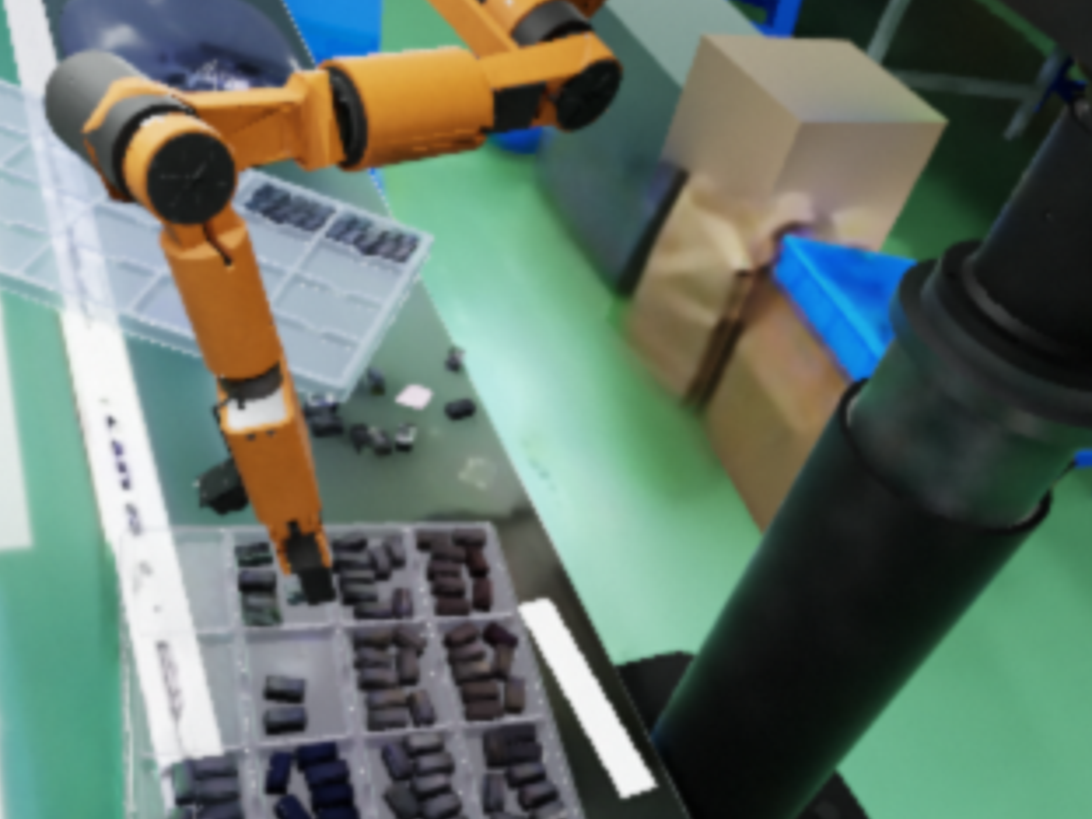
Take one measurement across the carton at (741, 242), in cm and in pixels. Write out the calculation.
Actual span ~ 79.3 cm
Endpoints: (665, 395), (842, 42)
Apparent span = sqrt((842 - 665)**2 + (395 - 42)**2) = 395 px
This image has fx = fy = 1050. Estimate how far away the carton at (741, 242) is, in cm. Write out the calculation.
Distance = focal length * actual span / apparent span = 1050 * 79.3 / 395 = 210.8 cm
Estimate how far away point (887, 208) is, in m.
2.17
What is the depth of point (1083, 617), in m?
2.23
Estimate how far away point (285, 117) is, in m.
0.57
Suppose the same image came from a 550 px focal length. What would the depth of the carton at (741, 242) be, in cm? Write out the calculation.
Distance = focal length * actual span / apparent span = 550 * 79.3 / 395 = 110.4 cm
